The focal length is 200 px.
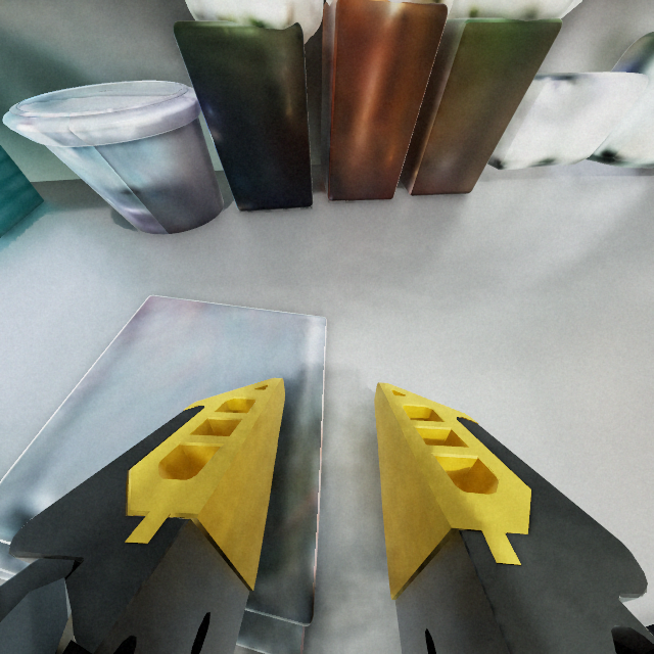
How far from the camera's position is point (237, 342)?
13.7 centimetres

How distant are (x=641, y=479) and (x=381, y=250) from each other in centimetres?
21.4

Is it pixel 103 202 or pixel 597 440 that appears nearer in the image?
pixel 597 440

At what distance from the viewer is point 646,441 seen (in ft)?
0.36

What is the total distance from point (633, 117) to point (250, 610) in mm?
606

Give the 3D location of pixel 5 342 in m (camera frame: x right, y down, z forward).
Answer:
(-0.230, 0.011, 0.141)

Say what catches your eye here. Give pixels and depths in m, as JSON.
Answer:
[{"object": "dark tapered container", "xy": [268, 93], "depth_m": 0.162}, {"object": "reddish-brown container", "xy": [398, 52], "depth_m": 0.160}, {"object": "tub", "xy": [82, 127], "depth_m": 0.130}]

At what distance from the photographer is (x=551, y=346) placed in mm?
143

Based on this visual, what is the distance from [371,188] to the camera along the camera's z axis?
24.2 cm

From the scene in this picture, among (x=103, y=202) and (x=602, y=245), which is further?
(x=103, y=202)

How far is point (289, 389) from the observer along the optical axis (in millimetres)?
120

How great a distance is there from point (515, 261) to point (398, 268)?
119 millimetres

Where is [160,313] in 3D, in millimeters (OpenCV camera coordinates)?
(-126, -10, 150)

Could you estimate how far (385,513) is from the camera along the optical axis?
0.07 metres

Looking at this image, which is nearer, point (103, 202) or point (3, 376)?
point (3, 376)

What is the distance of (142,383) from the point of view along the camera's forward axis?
122mm

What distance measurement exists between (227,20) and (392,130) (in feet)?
0.49

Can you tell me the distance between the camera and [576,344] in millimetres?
144
